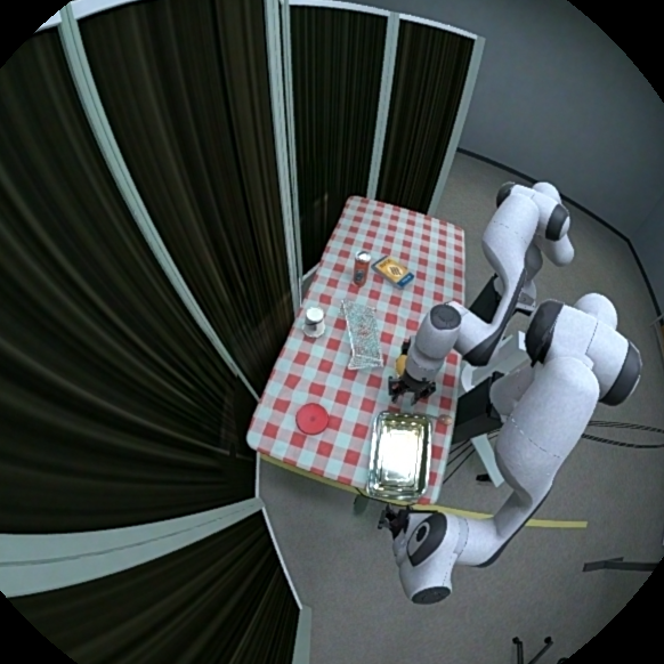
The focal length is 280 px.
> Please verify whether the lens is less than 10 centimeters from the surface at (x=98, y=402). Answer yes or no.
no
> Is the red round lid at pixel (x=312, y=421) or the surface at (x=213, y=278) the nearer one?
surface at (x=213, y=278)
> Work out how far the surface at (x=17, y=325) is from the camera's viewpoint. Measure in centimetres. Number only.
16.1
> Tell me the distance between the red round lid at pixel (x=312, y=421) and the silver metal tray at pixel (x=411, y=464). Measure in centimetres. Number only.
32.3
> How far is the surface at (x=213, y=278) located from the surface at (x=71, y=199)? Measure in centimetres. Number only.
46.3
